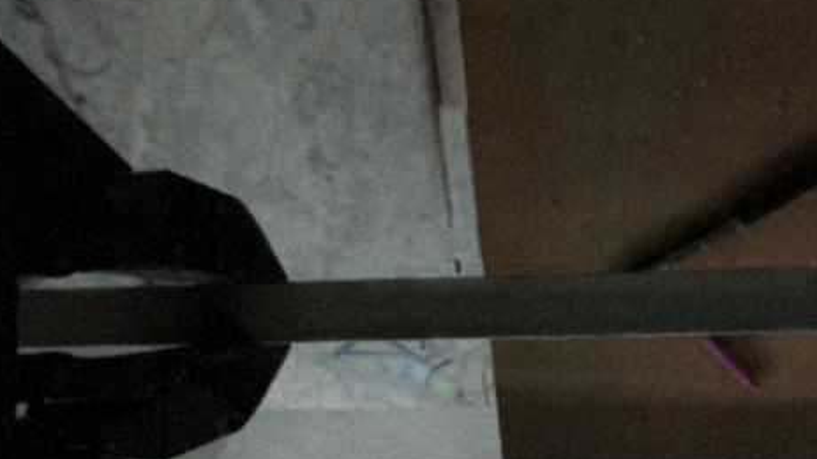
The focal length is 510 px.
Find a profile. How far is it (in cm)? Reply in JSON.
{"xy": [736, 295], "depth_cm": 15.8}
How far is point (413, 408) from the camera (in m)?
2.110
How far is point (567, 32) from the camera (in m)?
0.211
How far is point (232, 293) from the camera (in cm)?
17.0
